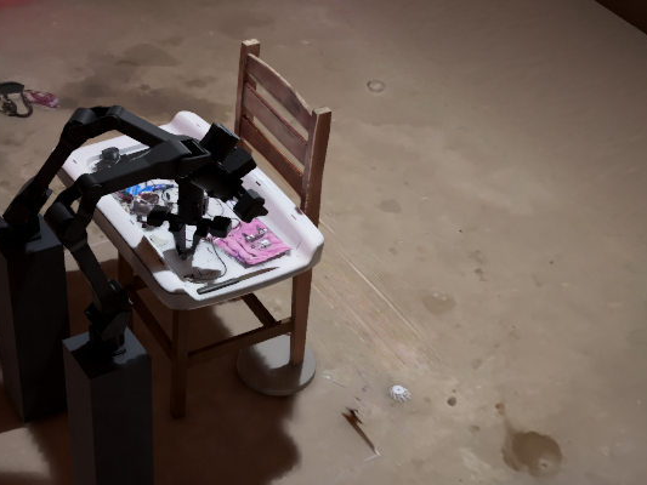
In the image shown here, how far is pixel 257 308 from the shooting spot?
124.17 inches

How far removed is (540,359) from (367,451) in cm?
65.1

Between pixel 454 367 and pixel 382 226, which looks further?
pixel 382 226

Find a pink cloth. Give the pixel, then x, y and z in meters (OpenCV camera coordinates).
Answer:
(236, 241), at (-0.209, -0.001, 2.790)

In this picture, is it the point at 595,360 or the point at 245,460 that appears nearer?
the point at 245,460

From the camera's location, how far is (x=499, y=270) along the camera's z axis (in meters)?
3.698

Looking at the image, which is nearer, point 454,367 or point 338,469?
point 338,469

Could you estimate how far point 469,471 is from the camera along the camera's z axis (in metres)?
3.053

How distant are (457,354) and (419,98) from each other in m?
1.365

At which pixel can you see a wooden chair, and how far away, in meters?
(251,136), 3.020 meters

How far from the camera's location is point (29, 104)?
13.499ft

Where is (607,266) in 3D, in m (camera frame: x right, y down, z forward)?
(0.919, 0.077, 3.769)

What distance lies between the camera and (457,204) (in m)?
3.947

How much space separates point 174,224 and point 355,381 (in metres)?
0.863

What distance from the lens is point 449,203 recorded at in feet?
12.954

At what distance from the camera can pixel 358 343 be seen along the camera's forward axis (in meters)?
3.382

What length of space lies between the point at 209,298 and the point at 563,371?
1.239 metres

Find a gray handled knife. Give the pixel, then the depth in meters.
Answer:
(204, 290), 2.616 meters

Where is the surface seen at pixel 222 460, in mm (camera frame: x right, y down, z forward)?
(-259, 559, 3002)

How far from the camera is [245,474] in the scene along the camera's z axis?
2.973 m
